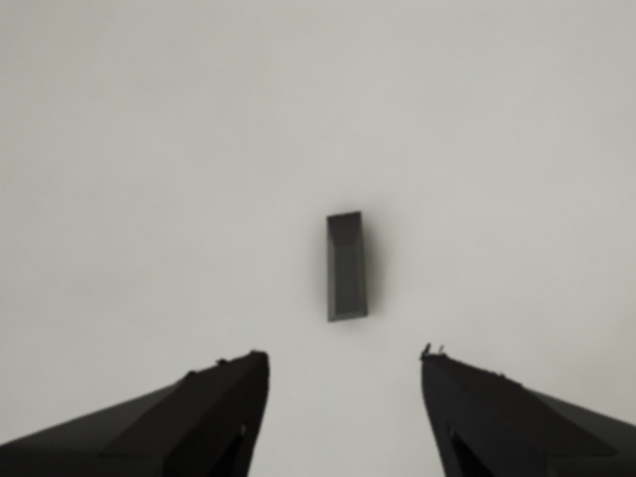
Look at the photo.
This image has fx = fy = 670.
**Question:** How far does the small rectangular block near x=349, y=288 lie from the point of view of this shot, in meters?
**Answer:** I'd say 0.24 meters.

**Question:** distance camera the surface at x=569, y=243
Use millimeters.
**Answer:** It's roughly 247 millimeters from the lens.

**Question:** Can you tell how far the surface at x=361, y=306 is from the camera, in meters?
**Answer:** Estimated at 0.24 meters.

